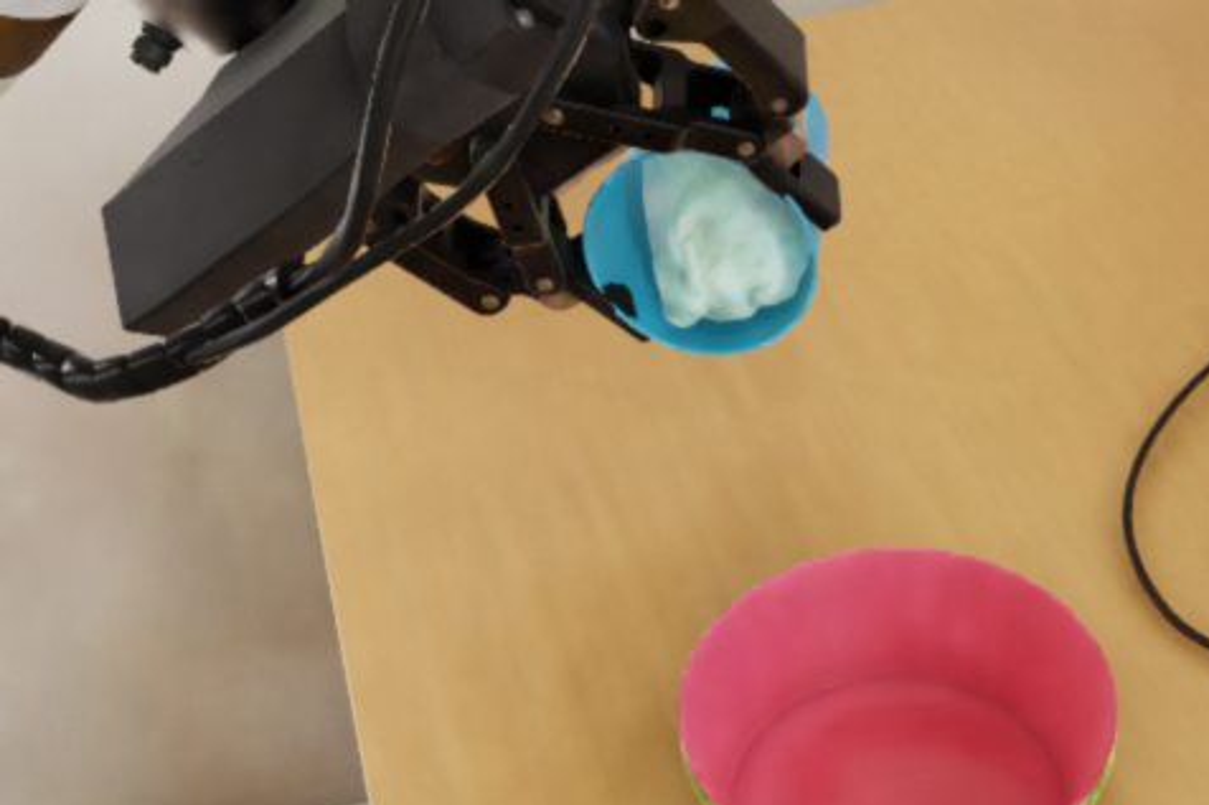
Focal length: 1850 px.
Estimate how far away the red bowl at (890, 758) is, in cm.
50.7
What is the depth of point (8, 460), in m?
1.035
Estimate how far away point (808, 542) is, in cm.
62.5
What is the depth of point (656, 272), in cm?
60.1
